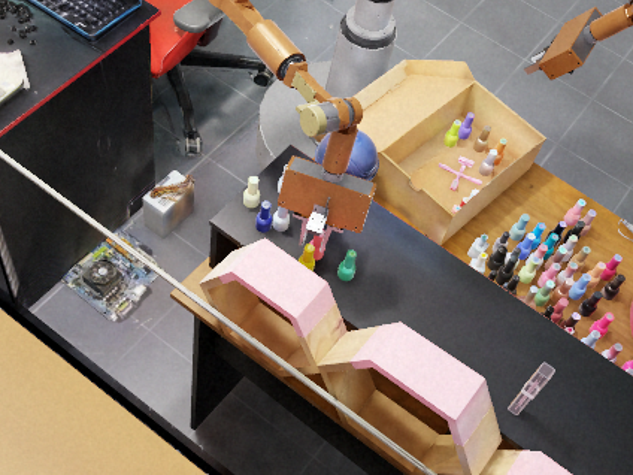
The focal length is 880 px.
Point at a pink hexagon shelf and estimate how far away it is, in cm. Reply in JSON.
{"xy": [223, 293], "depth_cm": 170.0}
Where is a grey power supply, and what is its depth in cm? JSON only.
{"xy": [158, 217], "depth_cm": 274.4}
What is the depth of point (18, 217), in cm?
229.4
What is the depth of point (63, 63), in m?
2.138
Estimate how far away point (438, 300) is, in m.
1.668
